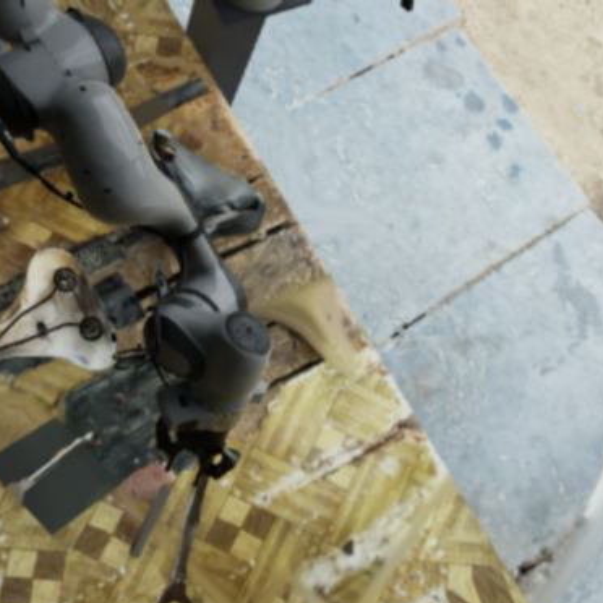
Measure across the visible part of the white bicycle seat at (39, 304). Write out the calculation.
True span ~ 18.7 cm
Opposite edges: (38, 356), (41, 249)
Apparent span = sqrt((41 - 38)**2 + (356 - 249)**2) = 107 px
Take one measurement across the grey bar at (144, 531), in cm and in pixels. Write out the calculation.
True span ~ 12.7 cm
Opposite edges: (132, 557), (167, 486)
Apparent span = sqrt((167 - 132)**2 + (557 - 486)**2) = 79 px
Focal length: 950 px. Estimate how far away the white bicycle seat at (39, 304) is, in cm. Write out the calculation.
Distance from the camera = focal length * true span / apparent span = 950 * 18.7 / 107 = 166.0 cm
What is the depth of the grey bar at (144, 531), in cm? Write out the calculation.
Distance from the camera = focal length * true span / apparent span = 950 * 12.7 / 79 = 152.7 cm
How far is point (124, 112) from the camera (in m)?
1.21
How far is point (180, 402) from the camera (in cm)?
134.9
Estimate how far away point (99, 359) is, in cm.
161.2
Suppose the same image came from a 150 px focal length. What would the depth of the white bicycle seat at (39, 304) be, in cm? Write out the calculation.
Distance from the camera = focal length * true span / apparent span = 150 * 18.7 / 107 = 26.2 cm
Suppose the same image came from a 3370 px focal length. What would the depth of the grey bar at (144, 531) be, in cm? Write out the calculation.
Distance from the camera = focal length * true span / apparent span = 3370 * 12.7 / 79 = 541.8 cm
